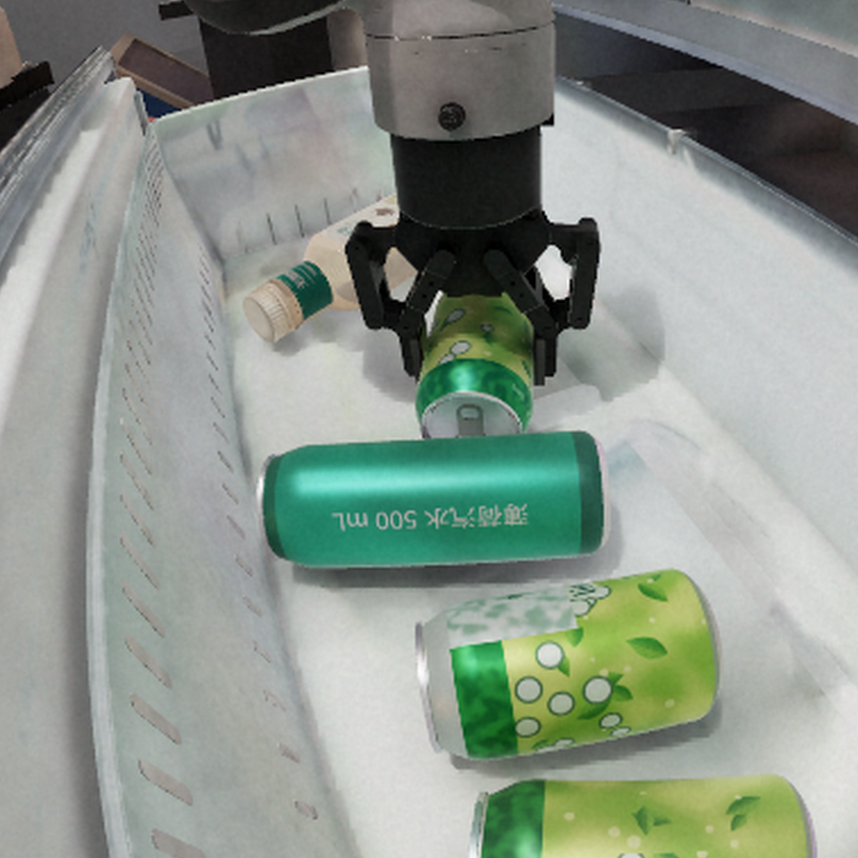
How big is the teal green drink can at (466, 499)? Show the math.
Actual span ≈ 16.4 cm
Opposite edges: (257, 511), (610, 492)
Span in the image = √((610 - 257)² + (511 - 492)²) = 354 px
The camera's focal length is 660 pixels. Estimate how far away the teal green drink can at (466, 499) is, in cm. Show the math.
Depth = focal length × actual span / span in the image = 660 × 16.4 / 354 = 30.6 cm
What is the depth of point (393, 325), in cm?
38.2
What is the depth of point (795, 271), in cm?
32.2
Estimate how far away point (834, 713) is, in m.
0.257
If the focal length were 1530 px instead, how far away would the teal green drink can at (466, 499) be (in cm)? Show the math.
Depth = focal length × actual span / span in the image = 1530 × 16.4 / 354 = 70.9 cm
